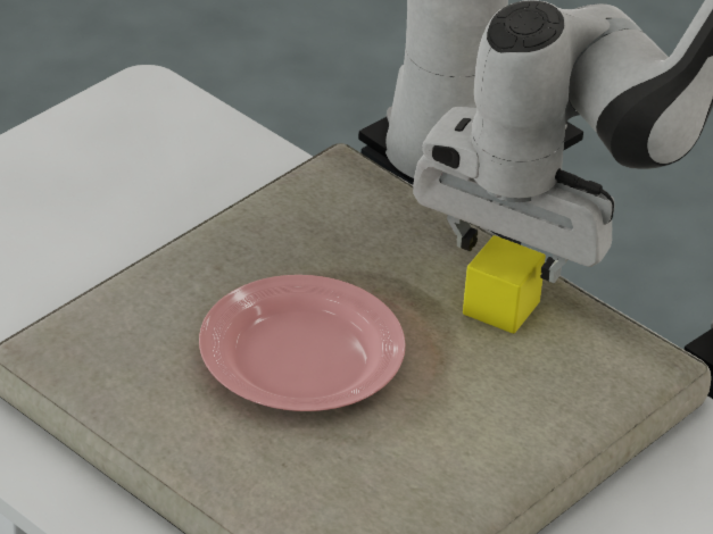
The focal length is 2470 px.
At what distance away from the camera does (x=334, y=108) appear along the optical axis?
4050mm

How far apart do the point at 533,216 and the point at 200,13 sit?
1.974 m

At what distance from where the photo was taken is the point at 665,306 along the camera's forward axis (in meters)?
3.698

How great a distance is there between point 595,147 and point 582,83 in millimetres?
1737

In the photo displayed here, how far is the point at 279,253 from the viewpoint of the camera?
2529 millimetres

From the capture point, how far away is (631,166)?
2.268m

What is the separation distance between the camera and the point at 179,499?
2262 mm

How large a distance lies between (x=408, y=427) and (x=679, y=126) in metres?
0.385

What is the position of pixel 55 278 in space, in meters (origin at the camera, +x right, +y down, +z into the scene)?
(-0.312, 0.012, 2.560)

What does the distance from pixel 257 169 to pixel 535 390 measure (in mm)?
493

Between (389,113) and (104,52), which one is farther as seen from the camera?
(104,52)

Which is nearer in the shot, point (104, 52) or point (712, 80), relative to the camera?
point (712, 80)

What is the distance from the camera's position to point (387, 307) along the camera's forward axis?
7.985 feet

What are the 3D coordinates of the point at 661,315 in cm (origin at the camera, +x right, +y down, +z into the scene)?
(45.5, 7.2, 368.1)

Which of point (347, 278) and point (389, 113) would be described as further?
point (389, 113)

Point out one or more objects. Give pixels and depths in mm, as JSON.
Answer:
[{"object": "yellow block", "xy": [504, 286], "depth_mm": 2419}, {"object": "pink plate", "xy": [272, 340], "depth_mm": 2419}]

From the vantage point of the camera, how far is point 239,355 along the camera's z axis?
2396 mm

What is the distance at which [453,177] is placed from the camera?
2.388 metres
